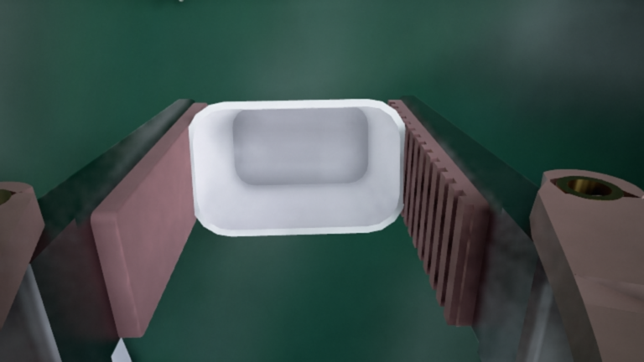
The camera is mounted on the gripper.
[request] need width of the white plastic shell @ (234, 194)
[reply] 1.1 inches
[request] Report the longest visible dimension of the white plastic shell @ (234, 194).
[reply] 1.7 inches
